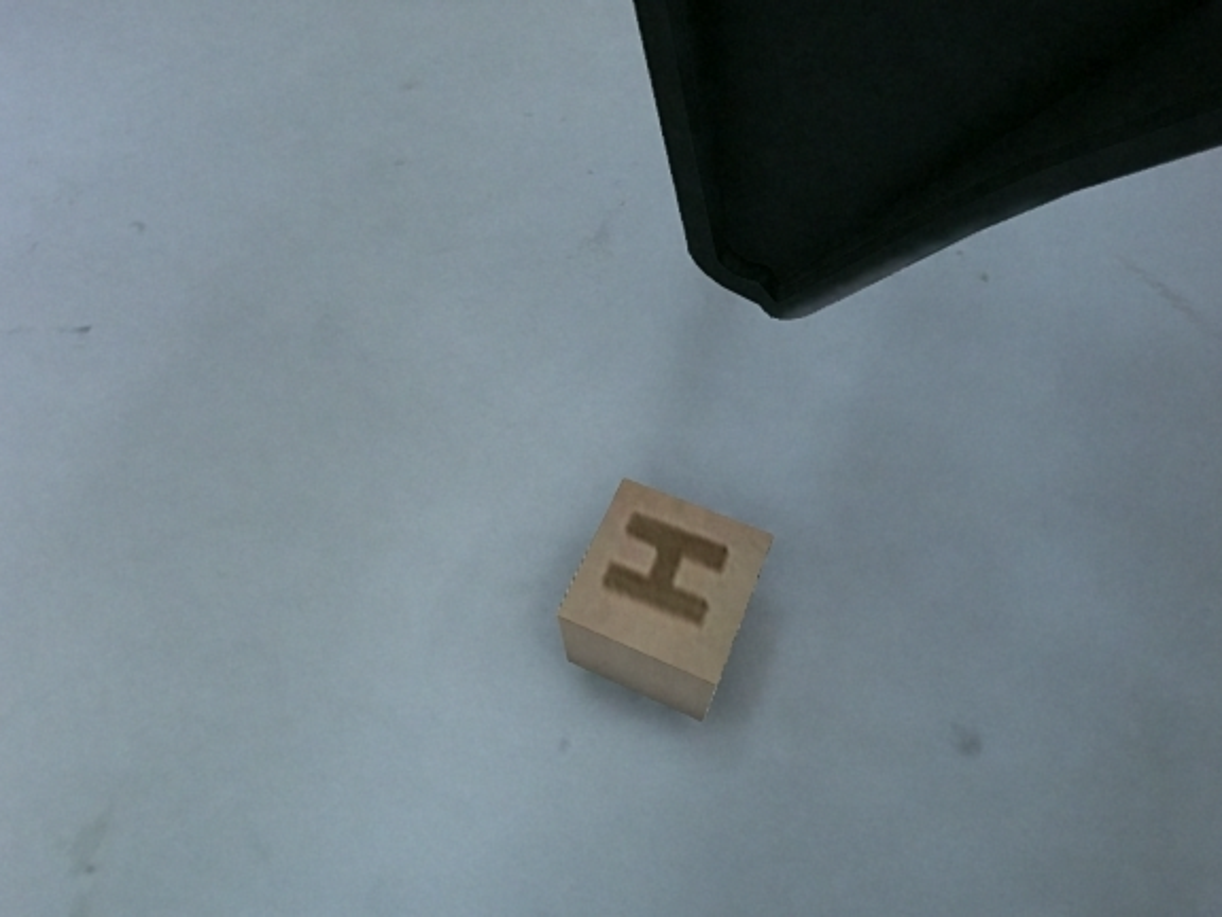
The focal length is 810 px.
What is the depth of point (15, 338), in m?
0.216
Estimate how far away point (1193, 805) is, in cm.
14.6
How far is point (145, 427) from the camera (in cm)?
20.0
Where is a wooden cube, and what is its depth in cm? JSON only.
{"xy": [637, 595], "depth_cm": 14.0}
